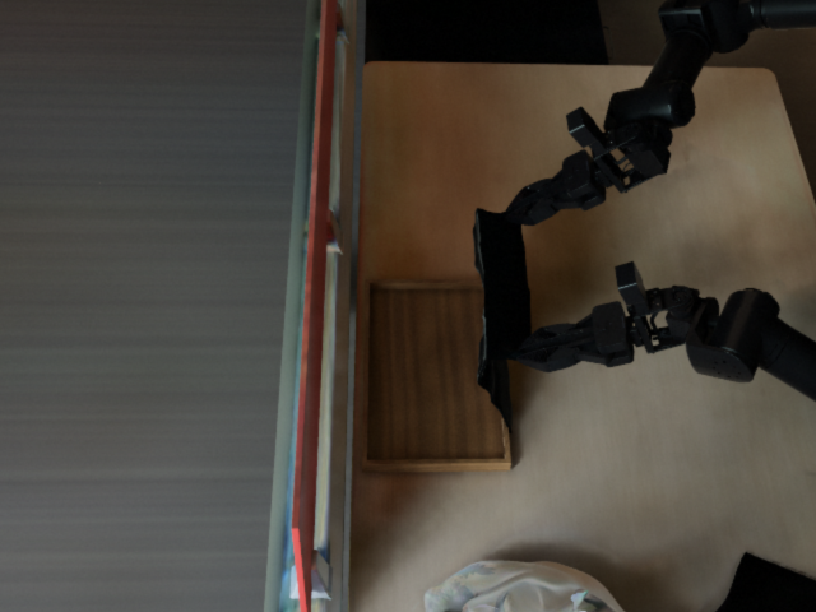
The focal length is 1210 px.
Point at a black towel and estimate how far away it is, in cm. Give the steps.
Location: (496, 235)
Endpoints: (500, 212), (506, 427)
Apparent size = sqrt((506 - 500)^2 + (427 - 212)^2) = 215 px
Real size ≈ 35.7 cm
Depth = focal length * real size / apparent size = 1210 * 35.7 / 215 = 200.9 cm
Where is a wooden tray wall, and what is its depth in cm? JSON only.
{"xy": [439, 467], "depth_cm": 195.6}
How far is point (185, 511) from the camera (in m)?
2.712
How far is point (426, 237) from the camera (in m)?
2.298
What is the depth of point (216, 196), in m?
3.346
